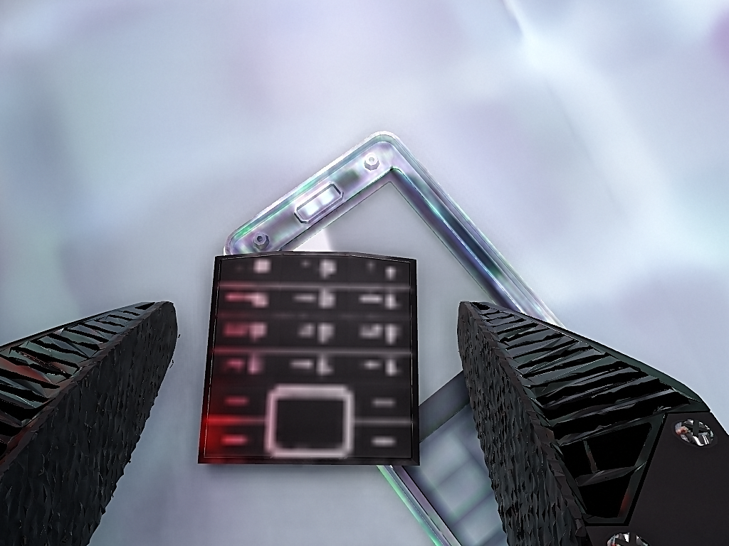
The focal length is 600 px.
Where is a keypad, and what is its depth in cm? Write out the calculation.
Position in the image: (307, 329)
Endpoints: (308, 464), (310, 251)
Size in pixels = √((310 − 308)² + (464 − 251)²) = 213 px
Physical size ≈ 5.0 cm
Distance = focal length × physical size / size in pixels = 600 × 5.0 / 213 = 14.1 cm
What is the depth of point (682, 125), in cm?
16.7
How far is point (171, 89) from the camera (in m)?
0.170
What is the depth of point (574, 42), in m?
0.174
